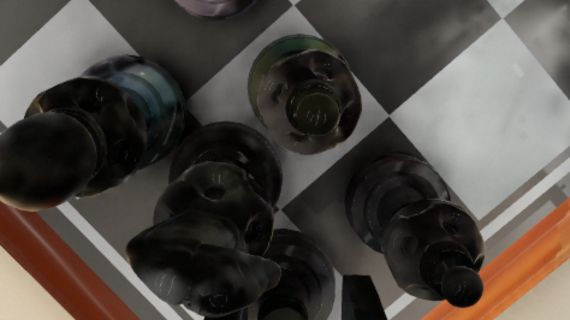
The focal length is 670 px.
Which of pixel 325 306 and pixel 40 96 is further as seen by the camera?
pixel 325 306

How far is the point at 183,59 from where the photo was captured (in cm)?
18.0

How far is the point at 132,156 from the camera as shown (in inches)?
5.32

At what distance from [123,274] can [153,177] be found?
0.03 m

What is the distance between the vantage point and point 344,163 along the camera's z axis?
0.19 metres

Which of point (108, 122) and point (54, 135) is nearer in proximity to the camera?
point (54, 135)

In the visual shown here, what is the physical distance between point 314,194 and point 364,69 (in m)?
0.04

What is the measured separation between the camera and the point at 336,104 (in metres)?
0.12

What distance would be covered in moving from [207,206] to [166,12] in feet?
0.23

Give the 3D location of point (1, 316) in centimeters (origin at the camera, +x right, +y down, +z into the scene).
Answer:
(-9.0, 5.0, 21.3)

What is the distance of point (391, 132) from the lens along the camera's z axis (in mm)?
185

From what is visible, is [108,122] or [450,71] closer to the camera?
[108,122]

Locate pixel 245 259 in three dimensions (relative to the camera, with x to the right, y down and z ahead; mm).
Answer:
(-6, 16, 110)

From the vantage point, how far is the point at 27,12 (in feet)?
0.58

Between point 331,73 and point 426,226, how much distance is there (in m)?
0.04

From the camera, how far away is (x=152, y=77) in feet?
0.56

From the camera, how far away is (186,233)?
11.3 centimetres
